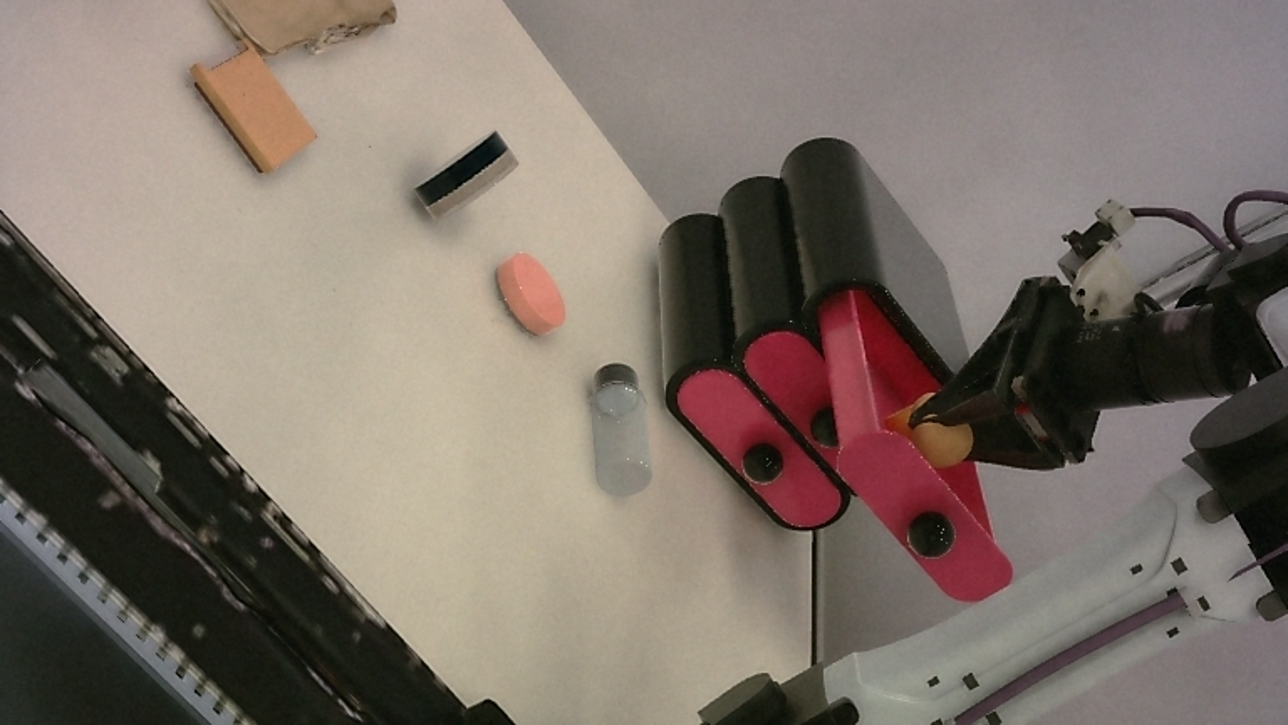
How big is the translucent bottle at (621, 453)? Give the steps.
Physical size ~ 7.1 cm
Edge pixels: (617, 389), (625, 494)
Size in the image = sqrt((625 - 617)**2 + (494 - 389)**2) = 105 px
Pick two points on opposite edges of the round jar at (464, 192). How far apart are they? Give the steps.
Physical size ~ 6.3 cm
Edge pixels: (432, 216), (514, 157)
Size in the image = sqrt((514 - 432)**2 + (216 - 157)**2) = 101 px
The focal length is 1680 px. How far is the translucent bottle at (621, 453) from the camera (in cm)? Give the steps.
Distance = focal length * physical size / size in the image = 1680 * 7.1 / 105 = 113.6 cm
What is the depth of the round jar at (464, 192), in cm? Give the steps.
Distance = focal length * physical size / size in the image = 1680 * 6.3 / 101 = 104.8 cm
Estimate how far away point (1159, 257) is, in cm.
148.4
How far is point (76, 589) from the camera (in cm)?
63.5
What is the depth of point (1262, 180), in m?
1.439
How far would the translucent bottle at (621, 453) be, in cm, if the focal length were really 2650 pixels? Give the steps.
Distance = focal length * physical size / size in the image = 2650 * 7.1 / 105 = 179.2 cm
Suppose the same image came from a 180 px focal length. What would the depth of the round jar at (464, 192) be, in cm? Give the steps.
Distance = focal length * physical size / size in the image = 180 * 6.3 / 101 = 11.2 cm
